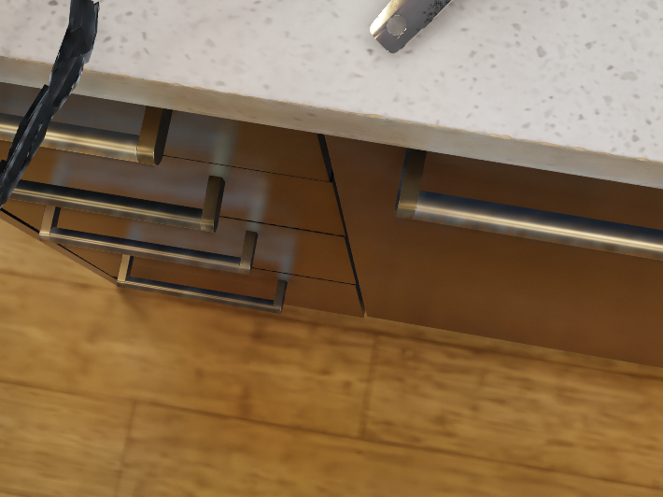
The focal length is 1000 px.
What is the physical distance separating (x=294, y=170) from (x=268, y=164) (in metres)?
0.015

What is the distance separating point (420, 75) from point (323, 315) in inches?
36.24

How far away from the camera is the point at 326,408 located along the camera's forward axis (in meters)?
1.290

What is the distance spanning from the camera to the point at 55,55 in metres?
0.420

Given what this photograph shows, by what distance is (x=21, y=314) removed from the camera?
1.341 meters

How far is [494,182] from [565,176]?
46mm

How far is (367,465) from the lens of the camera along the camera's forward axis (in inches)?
50.09

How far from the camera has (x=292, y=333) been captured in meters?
1.312

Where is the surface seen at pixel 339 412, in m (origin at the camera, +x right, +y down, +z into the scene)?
(0.010, 0.211, 1.288)

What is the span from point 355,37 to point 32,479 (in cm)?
104.0

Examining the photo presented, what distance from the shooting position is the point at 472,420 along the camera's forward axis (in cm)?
127.4

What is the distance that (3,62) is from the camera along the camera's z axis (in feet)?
1.404

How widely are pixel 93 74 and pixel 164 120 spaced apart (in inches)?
2.85

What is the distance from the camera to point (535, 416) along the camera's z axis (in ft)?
4.167

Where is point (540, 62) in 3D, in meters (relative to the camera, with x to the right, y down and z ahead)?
(0.085, -0.076, 0.406)

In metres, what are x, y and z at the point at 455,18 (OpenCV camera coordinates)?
(0.051, -0.094, 0.412)

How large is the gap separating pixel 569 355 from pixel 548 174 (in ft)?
2.762

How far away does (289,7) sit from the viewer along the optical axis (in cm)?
41.8
